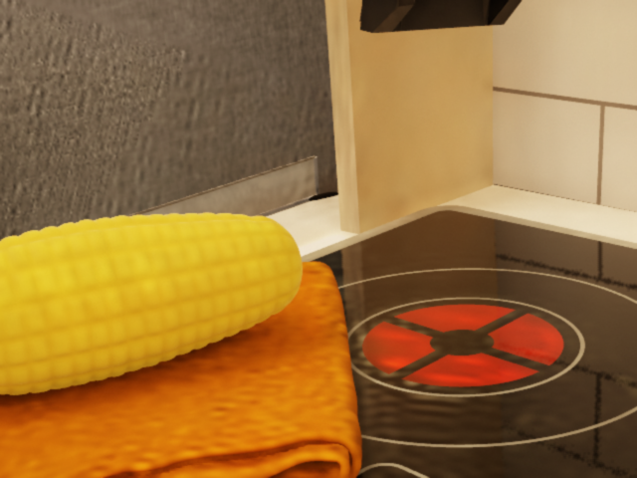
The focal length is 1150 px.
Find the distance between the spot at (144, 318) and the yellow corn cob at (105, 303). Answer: About 10 millimetres
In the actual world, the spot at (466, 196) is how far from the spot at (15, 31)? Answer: About 210 millimetres
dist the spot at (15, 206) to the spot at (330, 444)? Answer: About 314 millimetres
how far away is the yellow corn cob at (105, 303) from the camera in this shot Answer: About 245 millimetres
